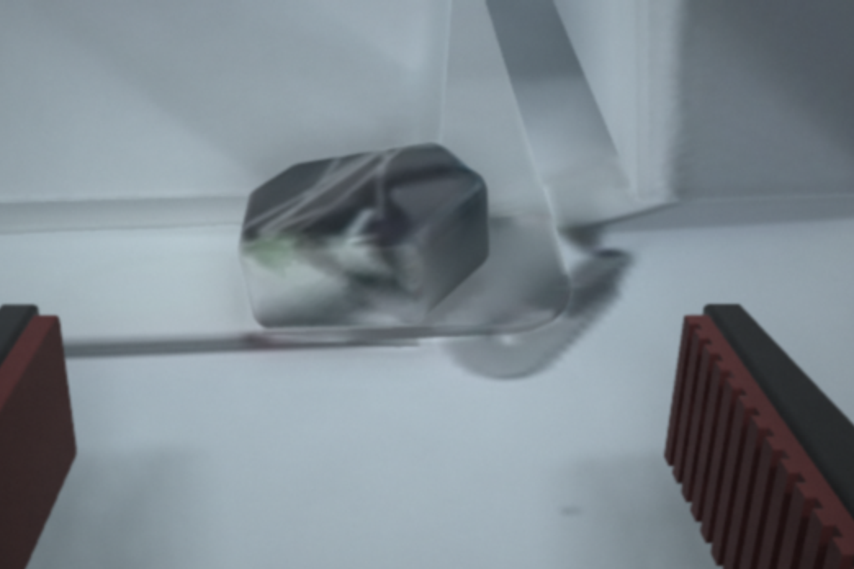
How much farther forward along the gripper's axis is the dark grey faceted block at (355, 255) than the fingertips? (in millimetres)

34 mm along the approach axis.

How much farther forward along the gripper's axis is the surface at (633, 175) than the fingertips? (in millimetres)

89 mm along the approach axis.

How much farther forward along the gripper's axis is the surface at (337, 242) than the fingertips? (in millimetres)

37 mm along the approach axis.

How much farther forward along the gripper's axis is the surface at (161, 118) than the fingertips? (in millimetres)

63 mm along the approach axis.

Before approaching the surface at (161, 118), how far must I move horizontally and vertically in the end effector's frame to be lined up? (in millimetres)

Move the gripper 39 mm to the left and 16 mm up.

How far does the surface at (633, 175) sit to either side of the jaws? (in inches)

Best guess: 2.3 in to the right.

